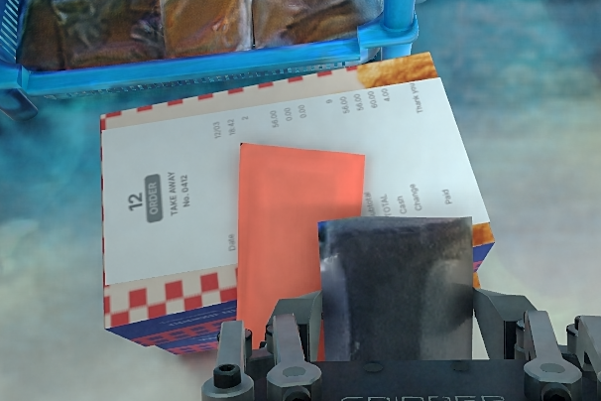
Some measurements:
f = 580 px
What's the approach-axis offset to the snack box located at column 157, row 212 from the fingertips? Say it as you would aloud.
Answer:
forty-six millimetres
gripper has to go left to reach the snack box located at column 157, row 212? Answer yes or no.
Answer:
yes
